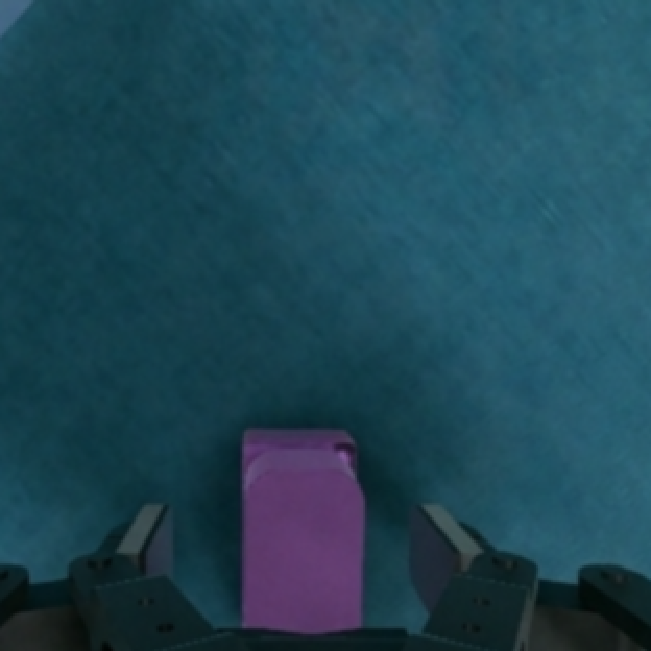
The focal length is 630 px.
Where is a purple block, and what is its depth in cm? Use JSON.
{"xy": [314, 499], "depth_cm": 14.5}
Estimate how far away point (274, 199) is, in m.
0.176
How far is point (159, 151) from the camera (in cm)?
17.5
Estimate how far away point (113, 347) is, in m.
0.180
